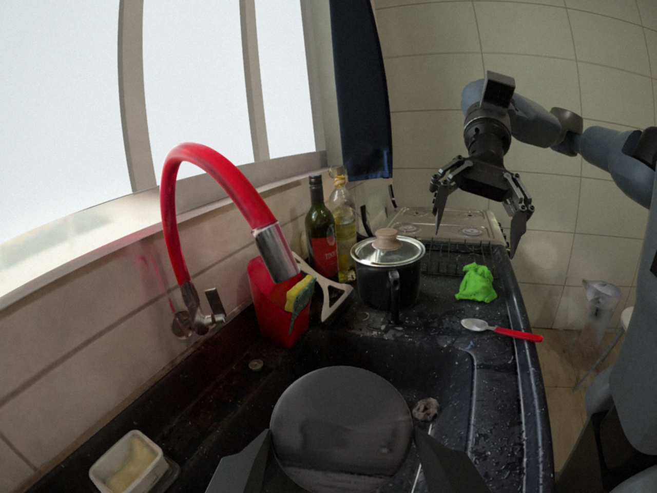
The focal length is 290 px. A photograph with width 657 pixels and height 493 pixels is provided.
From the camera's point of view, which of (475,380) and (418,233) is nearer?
(475,380)

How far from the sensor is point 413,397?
20.15 inches

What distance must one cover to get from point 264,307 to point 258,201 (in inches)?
13.12

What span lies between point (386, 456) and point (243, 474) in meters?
0.065

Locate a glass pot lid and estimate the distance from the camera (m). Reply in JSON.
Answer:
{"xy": [405, 246], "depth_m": 0.635}

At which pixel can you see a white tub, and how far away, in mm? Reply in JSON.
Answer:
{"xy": [110, 473], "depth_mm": 233}

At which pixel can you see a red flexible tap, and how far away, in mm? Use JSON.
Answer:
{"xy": [272, 248], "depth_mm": 224}

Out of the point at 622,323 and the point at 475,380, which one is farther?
the point at 622,323

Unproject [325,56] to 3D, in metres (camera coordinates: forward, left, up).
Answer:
(0.914, 0.012, 0.704)

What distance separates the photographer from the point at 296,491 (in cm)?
34.9

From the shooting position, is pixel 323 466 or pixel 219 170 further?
pixel 219 170

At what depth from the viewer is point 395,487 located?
339mm

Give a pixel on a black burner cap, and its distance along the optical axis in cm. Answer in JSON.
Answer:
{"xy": [364, 435], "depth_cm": 11.3}

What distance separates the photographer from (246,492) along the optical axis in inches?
2.77

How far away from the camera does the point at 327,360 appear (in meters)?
0.602

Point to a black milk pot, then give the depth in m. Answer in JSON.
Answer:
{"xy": [397, 284], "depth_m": 0.555}

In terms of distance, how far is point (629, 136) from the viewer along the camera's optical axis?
0.863 ft

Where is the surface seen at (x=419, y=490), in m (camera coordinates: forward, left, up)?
(0.315, -0.138, -0.371)

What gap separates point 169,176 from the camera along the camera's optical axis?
300 mm

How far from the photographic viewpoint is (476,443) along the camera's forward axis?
11.68 inches

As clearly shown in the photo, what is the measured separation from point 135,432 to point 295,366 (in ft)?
1.096

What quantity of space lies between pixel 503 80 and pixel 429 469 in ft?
1.386
